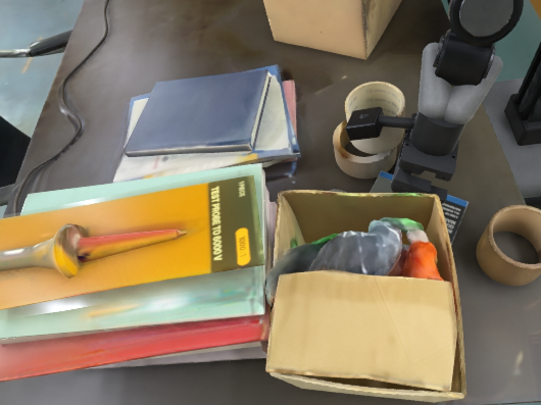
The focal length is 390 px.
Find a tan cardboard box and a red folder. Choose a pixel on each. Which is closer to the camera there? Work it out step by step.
Tan cardboard box: at (324, 320), depth ≈ 37.3 cm
Red folder: at (25, 359), depth ≈ 43.4 cm
Depths: 37.3 < 43.4
Answer: tan cardboard box
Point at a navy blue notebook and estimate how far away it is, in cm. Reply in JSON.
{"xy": [207, 123], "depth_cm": 67.7}
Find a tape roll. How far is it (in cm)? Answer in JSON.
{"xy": [536, 233], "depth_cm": 52.8}
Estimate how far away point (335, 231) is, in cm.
53.8
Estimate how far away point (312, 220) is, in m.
0.520
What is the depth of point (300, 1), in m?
0.732
